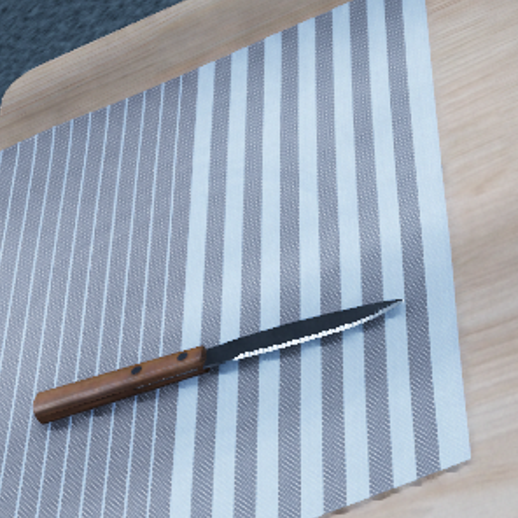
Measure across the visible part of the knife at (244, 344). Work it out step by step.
Actual size ≈ 19.5 cm
Edge pixels: (33, 411), (391, 299)
Apparent size = sqrt((391 - 33)^2 + (411 - 299)^2) = 375 px
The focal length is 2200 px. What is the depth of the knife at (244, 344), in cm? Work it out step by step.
Distance from the camera = focal length * actual size / apparent size = 2200 * 19.5 / 375 = 114.4 cm
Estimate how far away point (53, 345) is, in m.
1.19
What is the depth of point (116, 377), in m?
1.11
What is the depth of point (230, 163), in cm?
124.2
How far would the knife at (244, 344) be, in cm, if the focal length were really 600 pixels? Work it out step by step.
Distance from the camera = focal length * actual size / apparent size = 600 * 19.5 / 375 = 31.2 cm
